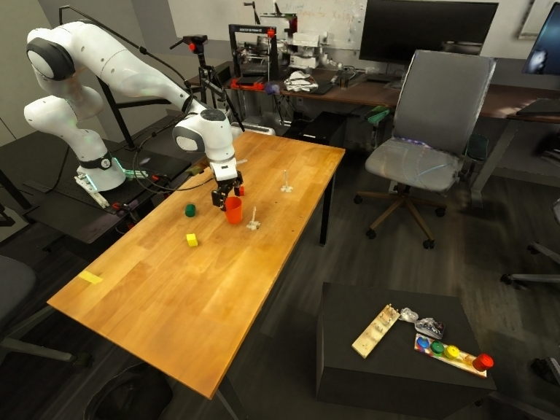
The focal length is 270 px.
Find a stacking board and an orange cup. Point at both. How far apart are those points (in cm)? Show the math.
Stacking board: pixel (463, 360), depth ≈ 86.5 cm
Orange cup: pixel (233, 201), depth ≈ 103.0 cm
Gap across the image ≈ 92.5 cm
Depth gap = 103.0 − 86.5 = 16.5 cm
Distance = √(gap across the image² + depth gap²) = √(92.5² + 16.5²) = 94.0 cm
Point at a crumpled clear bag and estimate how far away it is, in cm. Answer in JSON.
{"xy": [426, 324], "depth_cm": 92.8}
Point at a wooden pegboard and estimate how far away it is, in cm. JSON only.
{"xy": [372, 334], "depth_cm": 93.5}
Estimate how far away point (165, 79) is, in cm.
79.7
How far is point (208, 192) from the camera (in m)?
1.180
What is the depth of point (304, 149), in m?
1.424
